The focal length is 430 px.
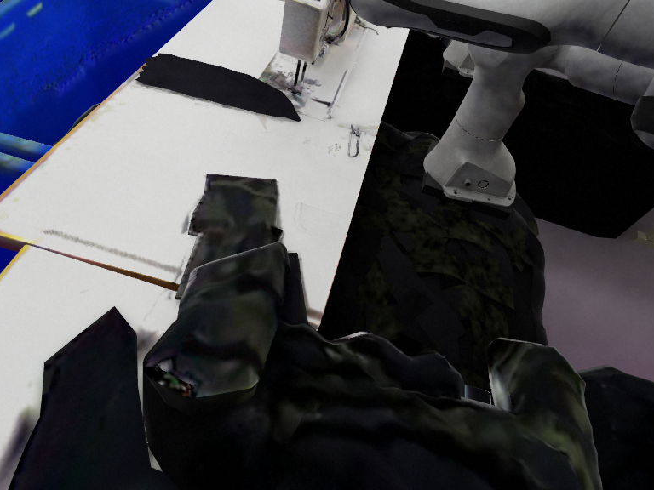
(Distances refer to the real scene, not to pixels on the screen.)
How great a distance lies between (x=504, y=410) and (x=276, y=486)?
38.2 centimetres

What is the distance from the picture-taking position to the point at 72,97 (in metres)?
1.74

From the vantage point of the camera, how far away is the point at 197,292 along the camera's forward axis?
25.37 inches

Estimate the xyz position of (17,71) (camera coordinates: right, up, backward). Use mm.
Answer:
(-1045, 587, -1425)

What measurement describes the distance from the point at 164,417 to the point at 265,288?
0.22m

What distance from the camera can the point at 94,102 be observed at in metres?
1.89

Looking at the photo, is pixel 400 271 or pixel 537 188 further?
pixel 537 188

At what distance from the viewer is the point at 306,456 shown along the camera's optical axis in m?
0.55

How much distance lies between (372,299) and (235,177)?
54.4 cm

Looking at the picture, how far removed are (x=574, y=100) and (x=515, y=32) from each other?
1952mm

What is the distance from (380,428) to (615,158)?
1.89 metres

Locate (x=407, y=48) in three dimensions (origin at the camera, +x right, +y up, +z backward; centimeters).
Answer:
(38.1, 93.8, -208.1)

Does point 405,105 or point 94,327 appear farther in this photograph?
point 405,105

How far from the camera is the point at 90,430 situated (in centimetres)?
56.9

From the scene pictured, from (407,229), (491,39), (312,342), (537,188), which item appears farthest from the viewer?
(537,188)

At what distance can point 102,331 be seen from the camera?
0.65m

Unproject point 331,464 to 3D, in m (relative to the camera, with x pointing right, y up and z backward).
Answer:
(0.005, -0.274, -0.543)

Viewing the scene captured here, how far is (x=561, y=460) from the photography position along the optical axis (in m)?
0.60

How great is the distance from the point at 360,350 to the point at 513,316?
831mm

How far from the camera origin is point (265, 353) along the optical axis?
0.59 metres

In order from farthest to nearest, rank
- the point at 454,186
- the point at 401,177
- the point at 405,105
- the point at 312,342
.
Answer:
the point at 405,105, the point at 401,177, the point at 454,186, the point at 312,342

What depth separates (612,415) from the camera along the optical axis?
77.5cm

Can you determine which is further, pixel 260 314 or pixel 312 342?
pixel 312 342
